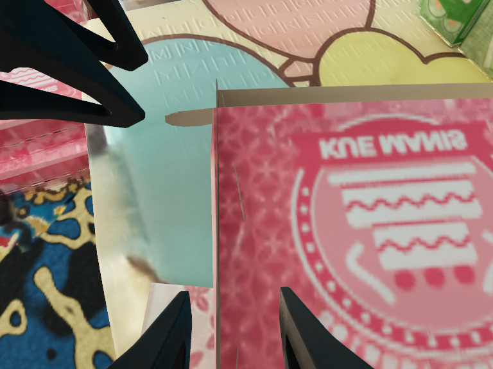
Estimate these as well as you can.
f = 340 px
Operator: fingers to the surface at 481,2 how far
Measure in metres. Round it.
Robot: 0.31 m
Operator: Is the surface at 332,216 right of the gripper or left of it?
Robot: right
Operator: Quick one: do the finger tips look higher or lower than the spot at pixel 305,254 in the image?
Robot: lower
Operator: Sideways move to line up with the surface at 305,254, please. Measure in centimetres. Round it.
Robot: right by 3 cm
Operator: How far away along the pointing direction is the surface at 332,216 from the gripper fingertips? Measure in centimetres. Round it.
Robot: 4 cm
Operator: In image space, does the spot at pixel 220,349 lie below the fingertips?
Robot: yes
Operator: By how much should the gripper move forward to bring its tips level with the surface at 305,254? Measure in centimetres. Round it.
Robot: 3 cm
